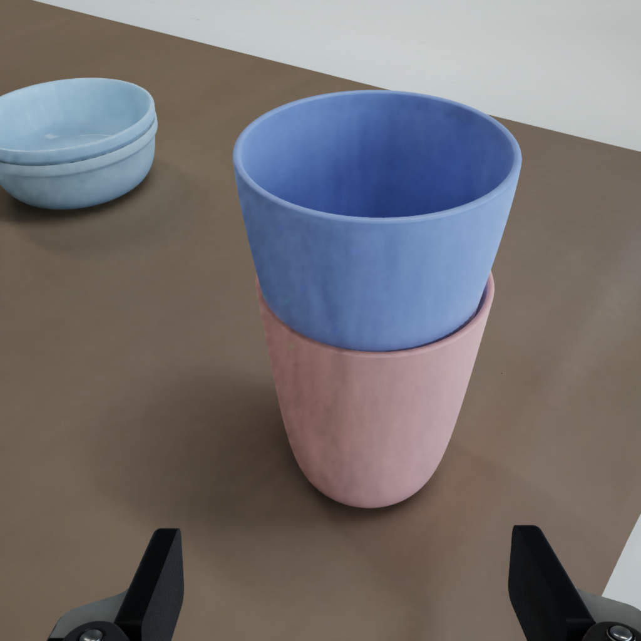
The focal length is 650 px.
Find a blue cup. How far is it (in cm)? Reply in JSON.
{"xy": [329, 176], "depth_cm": 23.5}
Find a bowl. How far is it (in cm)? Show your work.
Location: (69, 191)
Edge pixels: (11, 194), (154, 149)
Size in the image = sqrt((154 - 11)^2 + (194 - 149)^2) = 150 px
Real size: about 9.8 cm
Depth = focal length * real size / size in the image = 650 * 9.8 / 150 = 42.5 cm
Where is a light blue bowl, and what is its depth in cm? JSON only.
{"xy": [97, 117], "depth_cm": 49.9}
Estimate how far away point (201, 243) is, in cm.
41.1
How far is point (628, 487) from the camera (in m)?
0.27
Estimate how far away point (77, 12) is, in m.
0.79
